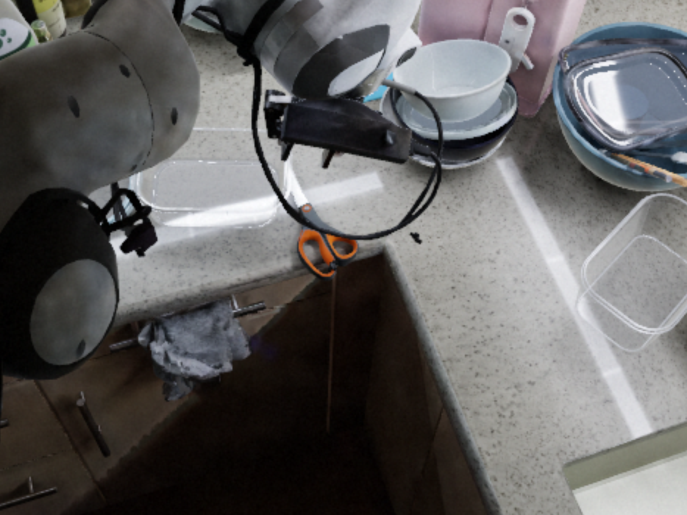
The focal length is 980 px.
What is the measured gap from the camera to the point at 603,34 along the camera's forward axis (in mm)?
1311

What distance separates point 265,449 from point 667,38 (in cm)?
103.3

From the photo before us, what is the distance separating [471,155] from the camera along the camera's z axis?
1.26 metres

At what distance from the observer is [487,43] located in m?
1.29

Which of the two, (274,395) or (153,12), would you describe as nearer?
(153,12)

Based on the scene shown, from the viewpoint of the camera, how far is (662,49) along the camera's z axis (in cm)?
124.9

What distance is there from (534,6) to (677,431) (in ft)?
1.82

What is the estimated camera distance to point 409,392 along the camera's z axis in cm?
144.5

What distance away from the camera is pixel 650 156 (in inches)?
50.47

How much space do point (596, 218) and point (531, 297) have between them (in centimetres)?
15.6

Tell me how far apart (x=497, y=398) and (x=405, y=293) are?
174mm

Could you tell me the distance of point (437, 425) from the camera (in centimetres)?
134.3

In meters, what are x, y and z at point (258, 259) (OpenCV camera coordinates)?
(-0.107, 0.003, 1.231)

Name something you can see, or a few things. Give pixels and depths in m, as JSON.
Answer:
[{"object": "clear container", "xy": [667, 255], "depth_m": 1.256}, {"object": "clear lid", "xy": [646, 111], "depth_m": 1.242}]

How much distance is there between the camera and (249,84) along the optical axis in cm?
137.3

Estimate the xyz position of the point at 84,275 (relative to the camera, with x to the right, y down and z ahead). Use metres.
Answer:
(-0.158, 0.011, 0.601)
